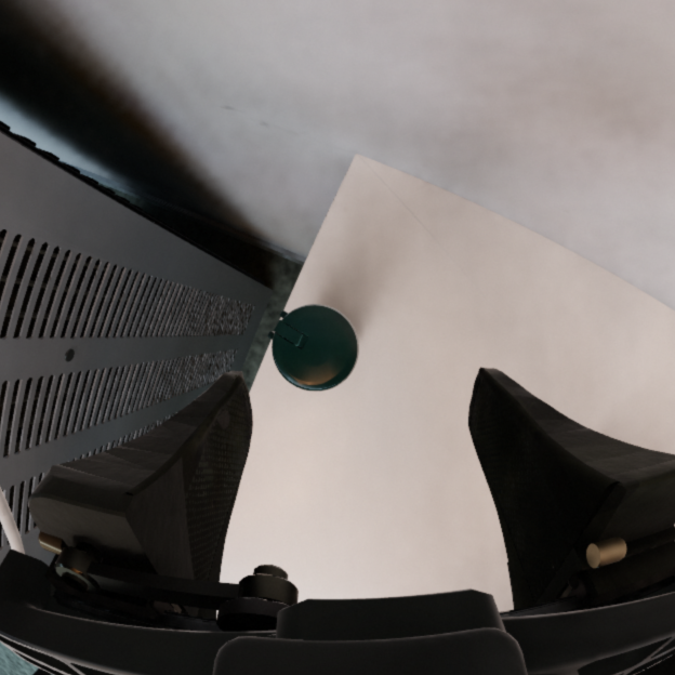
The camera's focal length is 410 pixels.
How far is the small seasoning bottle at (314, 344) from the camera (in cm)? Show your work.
True size: about 3.6 cm
Edges: (304, 305), (326, 390)
Size in the image = sqrt((326 - 304)^2 + (390 - 305)^2) = 88 px
Depth = focal length * true size / size in the image = 410 * 3.6 / 88 = 16.8 cm
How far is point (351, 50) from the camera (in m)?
0.16
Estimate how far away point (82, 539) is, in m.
0.05
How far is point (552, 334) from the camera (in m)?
0.27
